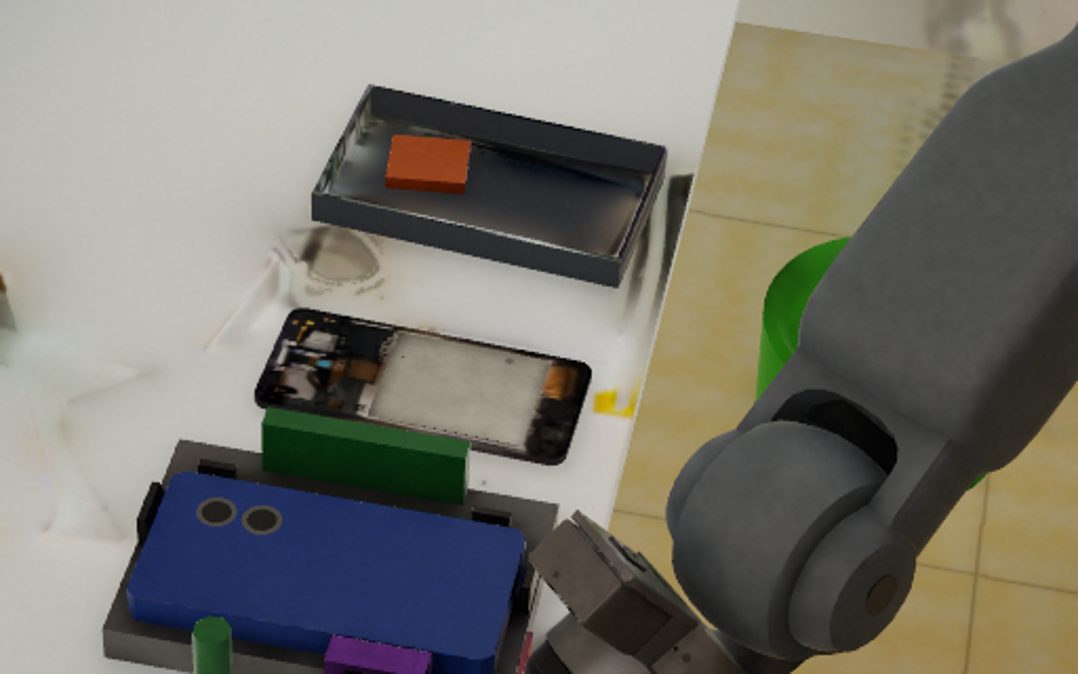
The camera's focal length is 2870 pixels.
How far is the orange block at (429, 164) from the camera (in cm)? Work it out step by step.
Actual size ≈ 4.4 cm
Edge pixels: (387, 161), (467, 167)
Apparent size = √((467 − 387)² + (167 − 161)²) = 80 px
Depth = focal length × actual size ÷ apparent size = 2870 × 4.4 ÷ 80 = 157.9 cm
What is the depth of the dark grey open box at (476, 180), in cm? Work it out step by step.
Actual size ≈ 18.1 cm
Edge pixels: (335, 149), (648, 218)
Apparent size = √((648 − 335)² + (218 − 149)²) = 321 px
Depth = focal length × actual size ÷ apparent size = 2870 × 18.1 ÷ 321 = 161.8 cm
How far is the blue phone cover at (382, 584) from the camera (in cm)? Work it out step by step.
Actual size ≈ 17.3 cm
Edge pixels: (145, 543), (511, 607)
Apparent size = √((511 − 145)² + (607 − 543)²) = 372 px
Depth = focal length × actual size ÷ apparent size = 2870 × 17.3 ÷ 372 = 133.5 cm
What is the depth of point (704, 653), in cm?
114.9
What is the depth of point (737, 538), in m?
1.145
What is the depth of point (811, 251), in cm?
249.4
